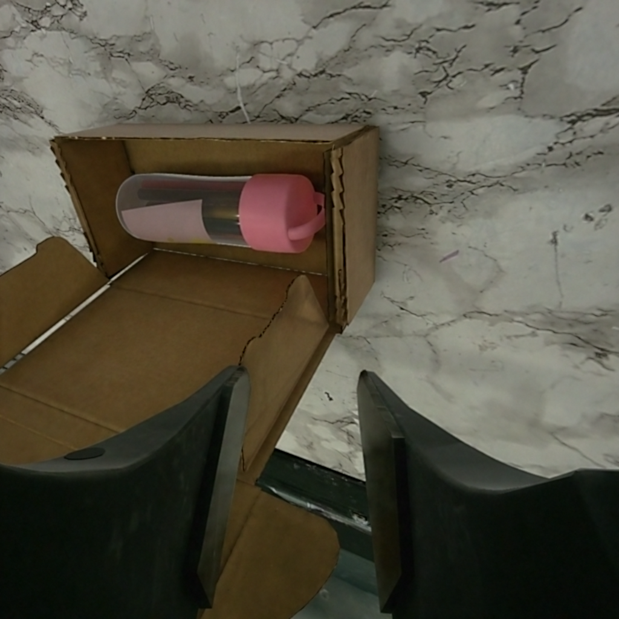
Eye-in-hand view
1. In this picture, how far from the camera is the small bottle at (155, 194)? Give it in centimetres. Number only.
24.4
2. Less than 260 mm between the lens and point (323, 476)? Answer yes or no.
No.
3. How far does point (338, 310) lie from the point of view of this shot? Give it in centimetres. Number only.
21.4
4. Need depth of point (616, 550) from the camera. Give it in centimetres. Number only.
2.8
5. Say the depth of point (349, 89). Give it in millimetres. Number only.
205
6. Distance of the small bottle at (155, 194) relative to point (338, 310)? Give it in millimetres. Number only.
131
